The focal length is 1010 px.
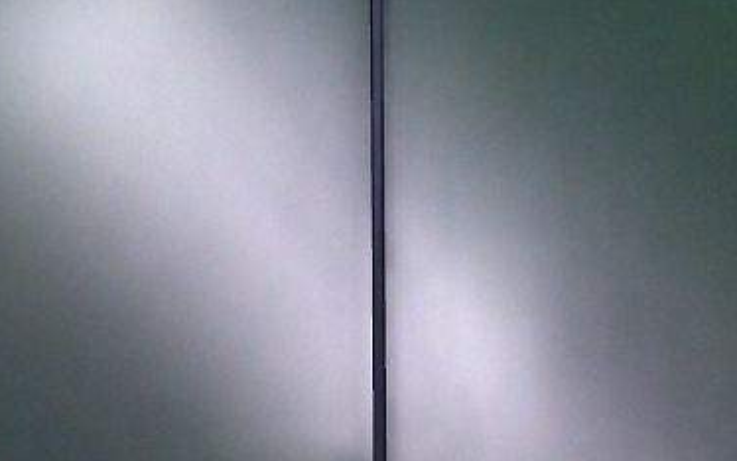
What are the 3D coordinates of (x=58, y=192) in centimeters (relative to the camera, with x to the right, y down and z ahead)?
(-3.8, -0.5, 12.4)

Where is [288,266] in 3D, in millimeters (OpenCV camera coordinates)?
(-10, 4, 123)

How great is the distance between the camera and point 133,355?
0.408ft

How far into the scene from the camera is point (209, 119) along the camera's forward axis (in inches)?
4.83

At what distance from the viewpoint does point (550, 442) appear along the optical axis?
0.399ft

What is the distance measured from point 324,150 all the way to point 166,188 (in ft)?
0.07

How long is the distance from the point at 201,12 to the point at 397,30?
0.079ft

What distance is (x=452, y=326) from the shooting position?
12.2 cm

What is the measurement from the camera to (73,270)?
0.12 metres

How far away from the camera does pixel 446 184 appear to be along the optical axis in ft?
0.40

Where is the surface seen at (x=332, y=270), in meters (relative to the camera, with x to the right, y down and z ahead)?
(-0.004, 0.005, 0.122)

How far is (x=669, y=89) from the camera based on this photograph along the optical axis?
0.12 meters

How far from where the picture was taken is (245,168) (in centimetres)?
12.3

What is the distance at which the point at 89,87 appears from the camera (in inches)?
4.86
